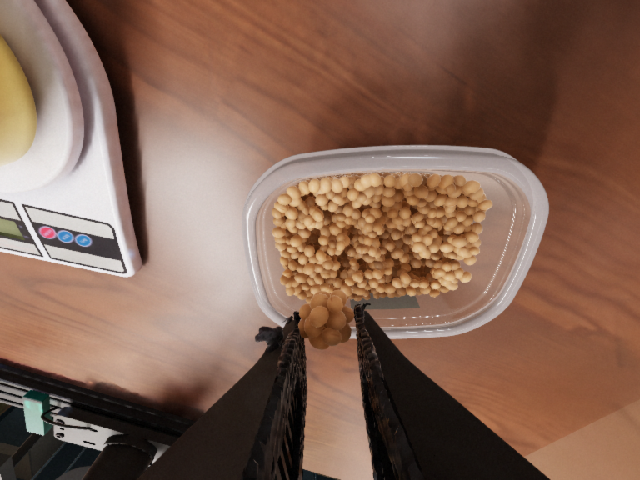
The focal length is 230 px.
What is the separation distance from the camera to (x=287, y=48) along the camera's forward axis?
0.149 m

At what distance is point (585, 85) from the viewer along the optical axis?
15.2 cm

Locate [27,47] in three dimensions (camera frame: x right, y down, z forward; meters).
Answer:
(-0.155, -0.102, 0.122)

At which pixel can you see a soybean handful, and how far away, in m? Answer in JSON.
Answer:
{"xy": [295, 238], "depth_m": 0.148}

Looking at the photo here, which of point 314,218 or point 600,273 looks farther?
point 600,273

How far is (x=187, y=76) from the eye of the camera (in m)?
0.157

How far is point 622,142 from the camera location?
0.545ft

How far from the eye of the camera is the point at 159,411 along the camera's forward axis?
338mm

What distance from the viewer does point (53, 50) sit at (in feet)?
0.407

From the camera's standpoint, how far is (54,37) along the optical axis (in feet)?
0.410

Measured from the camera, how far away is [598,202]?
0.610 feet

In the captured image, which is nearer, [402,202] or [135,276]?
[402,202]

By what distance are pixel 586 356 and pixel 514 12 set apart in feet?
1.155

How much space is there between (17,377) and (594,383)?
0.738m

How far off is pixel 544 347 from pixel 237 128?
0.386 metres

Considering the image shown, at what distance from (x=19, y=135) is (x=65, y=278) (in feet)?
0.573

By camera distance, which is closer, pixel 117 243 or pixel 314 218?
pixel 314 218

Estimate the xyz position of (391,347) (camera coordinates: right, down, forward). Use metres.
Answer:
(0.020, 0.031, 0.065)
